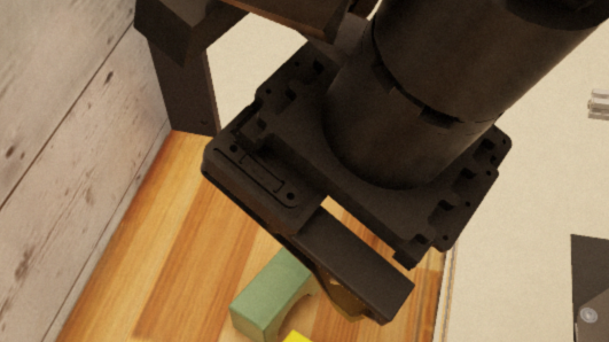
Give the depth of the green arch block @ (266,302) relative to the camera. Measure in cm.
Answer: ~42.1 cm.
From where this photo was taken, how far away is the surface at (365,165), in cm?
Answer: ~24.7 cm.
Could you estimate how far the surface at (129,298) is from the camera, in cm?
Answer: ~46.2 cm.
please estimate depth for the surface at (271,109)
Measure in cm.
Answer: ~26.4 cm.
